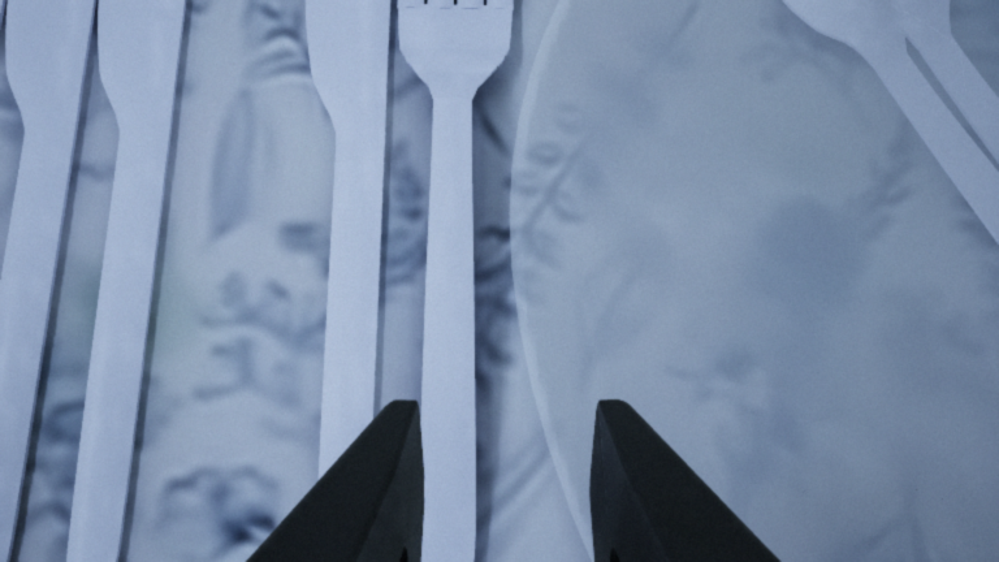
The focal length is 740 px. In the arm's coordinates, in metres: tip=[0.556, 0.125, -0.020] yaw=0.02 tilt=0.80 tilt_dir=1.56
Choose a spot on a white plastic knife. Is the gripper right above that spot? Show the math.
White plastic knife: pixel (336, 31)
Going straight down, the gripper lands at: (494, 452)
Offset right in the image: about -0.035 m
Offset up in the image: about 0.092 m
Image right, in the arm's axes = (cos(yaw), sin(yaw)) = (cos(0.02), sin(0.02)) = (1.000, 0.020)
Image up, in the arm's axes = (-sin(yaw), cos(yaw)) = (-0.020, 1.000)
Move = offset right * image right + offset up * image up = -0.035 * (1.000, 0.020) + 0.092 * (-0.020, 1.000) = (-0.037, 0.091) m
New position = tip + move = (0.556, 0.125) + (-0.037, 0.091) = (0.519, 0.216) m
Length of the move = sqrt((-0.037)^2 + 0.091^2) = 0.098 m
Lined up (within 0.02 m)? 0.098 >= 0.02, so no
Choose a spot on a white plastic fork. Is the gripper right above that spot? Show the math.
White plastic fork: pixel (442, 63)
Going straight down, the gripper lands at: (494, 452)
Offset right in the image: about -0.010 m
Offset up in the image: about 0.082 m
Image right, in the arm's axes = (cos(yaw), sin(yaw)) = (cos(0.02), sin(0.02)) = (1.000, 0.020)
Image up, in the arm's axes = (-sin(yaw), cos(yaw)) = (-0.020, 1.000)
Move = offset right * image right + offset up * image up = -0.010 * (1.000, 0.020) + 0.082 * (-0.020, 1.000) = (-0.012, 0.082) m
New position = tip + move = (0.556, 0.125) + (-0.012, 0.082) = (0.544, 0.207) m
Length of the move = sqrt((-0.012)^2 + 0.082^2) = 0.083 m
Lined up (within 0.02 m)? 0.083 >= 0.02, so no
